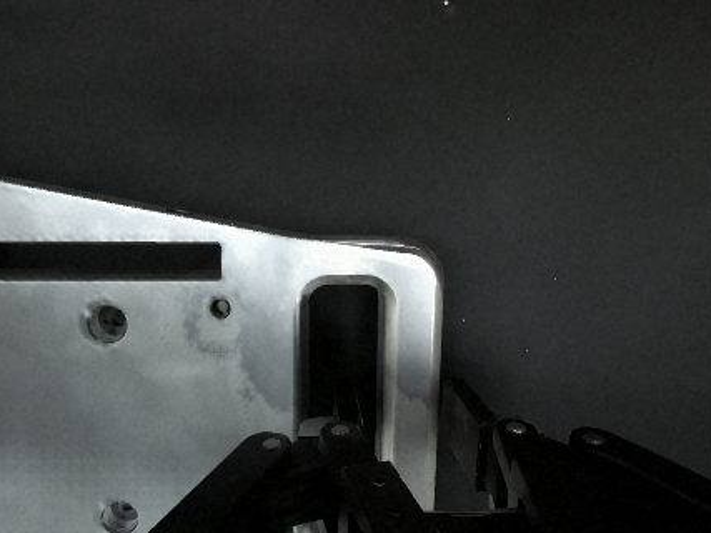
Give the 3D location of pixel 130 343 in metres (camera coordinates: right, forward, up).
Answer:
(-0.075, 0.150, -0.026)

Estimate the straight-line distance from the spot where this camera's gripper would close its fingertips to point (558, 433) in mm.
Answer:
72

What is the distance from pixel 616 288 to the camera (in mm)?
186

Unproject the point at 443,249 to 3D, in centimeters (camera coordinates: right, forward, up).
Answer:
(3.3, 17.7, 0.7)

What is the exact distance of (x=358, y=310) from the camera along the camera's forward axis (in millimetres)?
177

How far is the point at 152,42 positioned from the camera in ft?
0.511

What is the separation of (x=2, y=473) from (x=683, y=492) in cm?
19.8

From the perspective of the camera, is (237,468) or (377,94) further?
(377,94)

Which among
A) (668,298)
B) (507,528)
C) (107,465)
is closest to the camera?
(507,528)

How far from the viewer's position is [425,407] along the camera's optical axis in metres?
0.163

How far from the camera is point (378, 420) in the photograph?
171mm

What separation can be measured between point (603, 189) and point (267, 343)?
5.40 inches

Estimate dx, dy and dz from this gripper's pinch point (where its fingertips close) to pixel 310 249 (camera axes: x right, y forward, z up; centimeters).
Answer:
(-3.0, -2.3, 5.6)

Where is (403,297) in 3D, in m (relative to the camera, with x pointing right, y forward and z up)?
(0.016, 0.156, -0.010)

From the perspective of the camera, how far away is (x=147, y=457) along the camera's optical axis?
15.6cm

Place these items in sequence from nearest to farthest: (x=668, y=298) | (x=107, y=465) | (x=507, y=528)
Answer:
(x=507, y=528) < (x=107, y=465) < (x=668, y=298)

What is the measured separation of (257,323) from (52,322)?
66mm

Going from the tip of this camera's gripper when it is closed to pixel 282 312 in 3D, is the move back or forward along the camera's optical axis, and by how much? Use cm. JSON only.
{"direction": "back", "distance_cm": 2.1}

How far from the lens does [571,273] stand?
18.3 centimetres

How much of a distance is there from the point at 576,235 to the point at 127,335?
16.7 centimetres

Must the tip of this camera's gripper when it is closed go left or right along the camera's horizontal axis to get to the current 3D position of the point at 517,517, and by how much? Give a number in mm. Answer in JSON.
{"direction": "right", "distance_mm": 18}

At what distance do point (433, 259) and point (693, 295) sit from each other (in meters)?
0.113

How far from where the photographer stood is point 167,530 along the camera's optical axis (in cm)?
8.6

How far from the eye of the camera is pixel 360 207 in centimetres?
17.1

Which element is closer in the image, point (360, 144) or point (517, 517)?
point (517, 517)

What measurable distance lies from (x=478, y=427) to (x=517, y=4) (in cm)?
14.4
